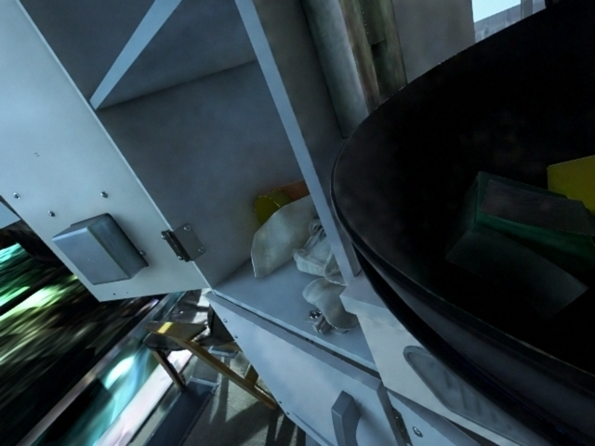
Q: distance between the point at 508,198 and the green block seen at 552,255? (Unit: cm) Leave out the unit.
2.1
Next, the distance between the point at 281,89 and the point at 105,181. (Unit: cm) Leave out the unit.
30.2
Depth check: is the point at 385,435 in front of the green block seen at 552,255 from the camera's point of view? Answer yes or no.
no
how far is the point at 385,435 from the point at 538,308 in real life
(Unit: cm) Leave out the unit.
20.6
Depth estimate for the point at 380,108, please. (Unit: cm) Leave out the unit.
11.5
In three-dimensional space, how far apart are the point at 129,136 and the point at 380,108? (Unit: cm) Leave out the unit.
27.3
